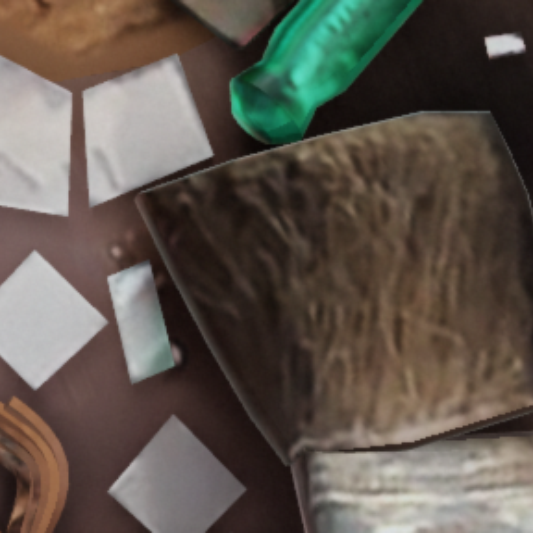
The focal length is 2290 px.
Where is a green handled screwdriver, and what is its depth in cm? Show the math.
Position in the image: (335, 39)
Edge pixels: (281, 21), (353, 82)
Size in the image = √((353 − 281)² + (82 − 21)²) = 94 px
Real size ≈ 1.8 cm
Depth = focal length × real size ÷ size in the image = 2290 × 1.8 ÷ 94 = 43.9 cm
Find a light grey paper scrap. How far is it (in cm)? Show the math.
Position in the image: (176, 504)
Edge pixels: (140, 453), (212, 525)
Size in the image = √((212 − 140)² + (525 − 453)²) = 102 px
Real size ≈ 1.9 cm
Depth = focal length × real size ÷ size in the image = 2290 × 1.9 ÷ 102 = 42.7 cm
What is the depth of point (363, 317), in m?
0.417
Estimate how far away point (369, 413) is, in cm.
40.9
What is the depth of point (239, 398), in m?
0.424
